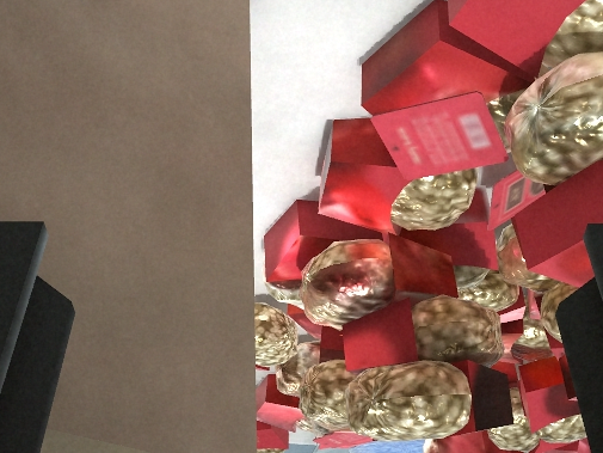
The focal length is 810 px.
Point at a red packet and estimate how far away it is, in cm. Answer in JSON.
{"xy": [371, 282], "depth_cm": 46.4}
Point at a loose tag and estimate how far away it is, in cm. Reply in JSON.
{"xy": [437, 148], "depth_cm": 40.5}
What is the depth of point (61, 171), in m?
0.23
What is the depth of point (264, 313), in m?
0.63
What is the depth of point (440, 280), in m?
0.49
